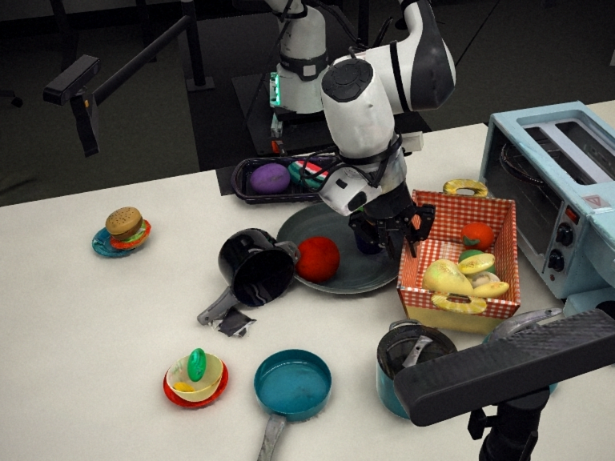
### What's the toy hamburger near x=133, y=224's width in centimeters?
8.2 cm.

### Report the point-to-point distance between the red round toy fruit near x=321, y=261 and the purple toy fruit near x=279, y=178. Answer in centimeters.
27.8 cm.

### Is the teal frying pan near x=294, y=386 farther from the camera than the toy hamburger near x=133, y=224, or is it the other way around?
The toy hamburger.

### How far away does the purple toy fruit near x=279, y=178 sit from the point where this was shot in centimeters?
121.7 cm.

